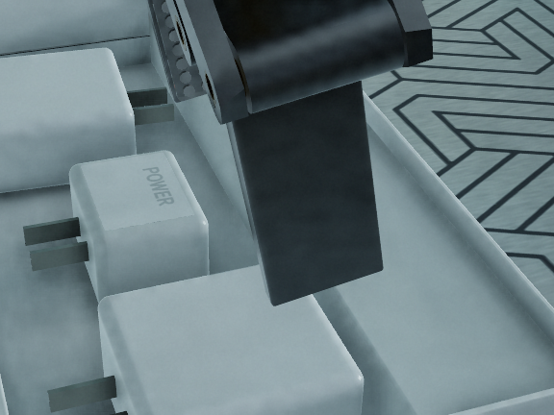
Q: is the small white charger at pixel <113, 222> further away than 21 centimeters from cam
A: Yes.
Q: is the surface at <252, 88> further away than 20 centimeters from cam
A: No.
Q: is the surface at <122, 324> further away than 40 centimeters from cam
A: No.
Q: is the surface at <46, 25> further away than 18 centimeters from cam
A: Yes.
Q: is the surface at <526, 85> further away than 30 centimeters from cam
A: Yes.
